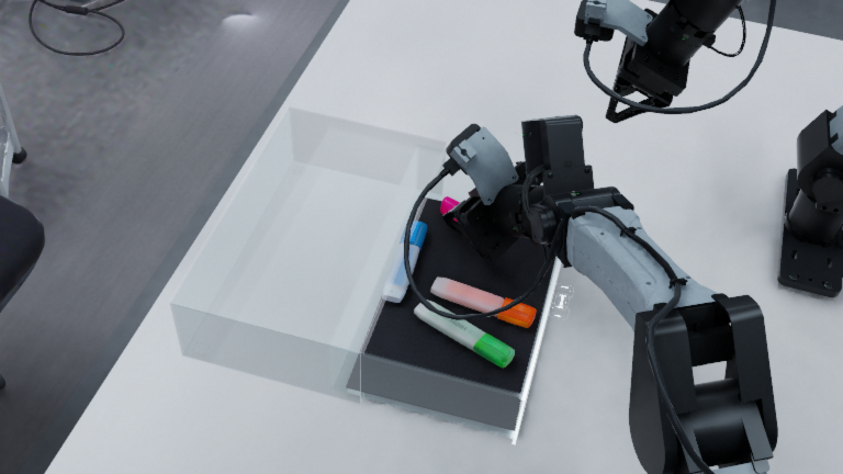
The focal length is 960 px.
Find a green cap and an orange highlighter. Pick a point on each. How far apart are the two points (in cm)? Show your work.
Green cap: at (504, 357), depth: about 99.8 cm
Orange highlighter: at (454, 288), depth: about 106.1 cm
Offset across the image: about 8.5 cm
Depth offset = 106.1 - 99.8 = 6.3 cm
Distance = sqrt(offset across the image^2 + depth offset^2) = sqrt(8.5^2 + 6.3^2) = 10.6 cm
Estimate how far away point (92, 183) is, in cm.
224.6
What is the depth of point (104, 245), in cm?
211.8
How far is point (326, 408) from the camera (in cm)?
97.5
